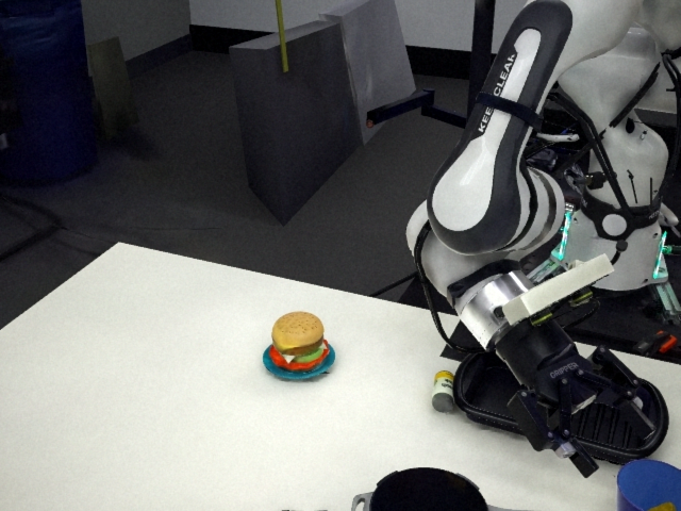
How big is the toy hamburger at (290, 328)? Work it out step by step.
Actual span ≈ 6.7 cm
Edges: (272, 328), (323, 328)
Span in the image = 323 - 272 = 51 px
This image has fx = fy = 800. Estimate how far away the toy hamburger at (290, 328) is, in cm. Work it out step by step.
Depth = focal length * actual span / span in the image = 800 * 6.7 / 51 = 105.1 cm
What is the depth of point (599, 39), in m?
0.797
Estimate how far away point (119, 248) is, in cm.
137.2
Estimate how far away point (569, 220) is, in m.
1.295
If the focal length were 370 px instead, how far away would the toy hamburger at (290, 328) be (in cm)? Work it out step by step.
Depth = focal length * actual span / span in the image = 370 * 6.7 / 51 = 48.6 cm
